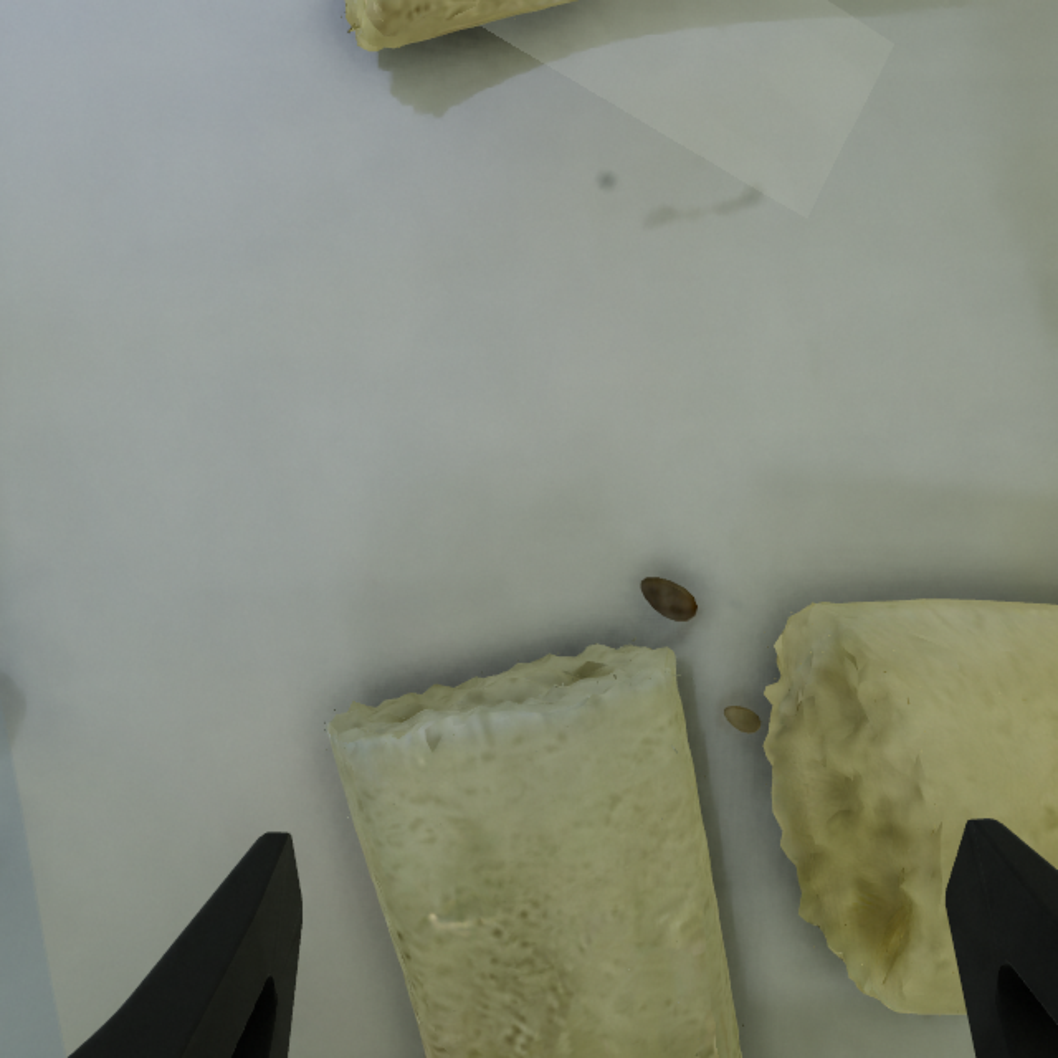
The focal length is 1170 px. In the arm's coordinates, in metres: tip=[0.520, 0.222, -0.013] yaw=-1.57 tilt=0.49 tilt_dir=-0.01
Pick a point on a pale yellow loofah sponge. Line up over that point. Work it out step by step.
Pale yellow loofah sponge: pixel (498, 837)
Where the gripper would land: (589, 709)
Gap right in the image ≈ -0.016 m
Gap up in the image ≈ -0.021 m
Image right, in the arm's axes = (cos(yaw), sin(yaw)) = (cos(-1.57), sin(-1.57)) = (0.001, -1.000)
Image up, in the arm's axes = (-sin(yaw), cos(yaw)) = (1.000, 0.001)
Move = gap right × image right + gap up × image up = -0.016 × (0.001, -1.000) + (-0.021) × (1.000, 0.001) = (-0.021, 0.016) m
New position = tip + move = (0.520, 0.222) + (-0.021, 0.016) = (0.499, 0.238) m
Distance to move = √((-0.021)² + 0.016²) = 0.026 m
Lined up to begin with (within 0.02 m)? 0.026 ≥ 0.02, so no
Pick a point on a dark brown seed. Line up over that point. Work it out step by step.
Dark brown seed: pixel (675, 604)
Where the gripper would land: (589, 709)
Gap right in the image ≈ 0.019 m
Gap up in the image ≈ 0.012 m
Image right, in the arm's axes = (cos(yaw), sin(yaw)) = (cos(-1.57), sin(-1.57)) = (0.001, -1.000)
Image up, in the arm's axes = (-sin(yaw), cos(yaw)) = (1.000, 0.001)
Move = gap right × image right + gap up × image up = 0.019 × (0.001, -1.000) + 0.012 × (1.000, 0.001) = (0.012, -0.019) m
New position = tip + move = (0.520, 0.222) + (0.012, -0.019) = (0.532, 0.203) m
Distance to move = √(0.012² + (-0.019)²) = 0.022 m
Lined up to begin with (within 0.02 m)? 0.022 ≥ 0.02, so no
